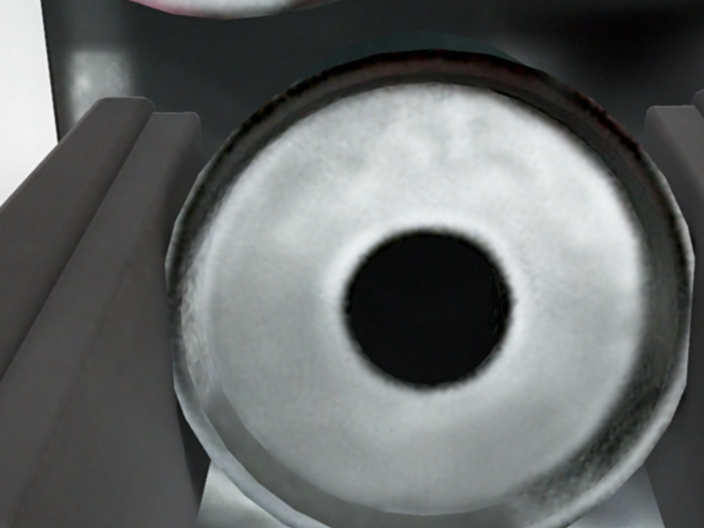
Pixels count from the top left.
Estimate the distance between the camera and the spot at (47, 355). Answer: 4.4 cm.
checking depth order, the spot at (569, 54) or the spot at (538, 317) nearer the camera? Answer: The spot at (538, 317).
Which object, the spot at (250, 101) or the spot at (340, 291), has more distance to the camera? Answer: The spot at (250, 101).
Which of the spot at (282, 437) or the spot at (219, 22) is the shorter distance from the camera? Answer: The spot at (282, 437).
For the log: distance between the spool located at (431, 323) and the spot at (569, 54)? Answer: 3.5 cm.
What's the depth to the spool located at (431, 323)? Answer: 7.5 cm.
Give an estimate of the distance between the spot at (47, 355) and the spot at (282, 437). Answer: 2.3 cm.
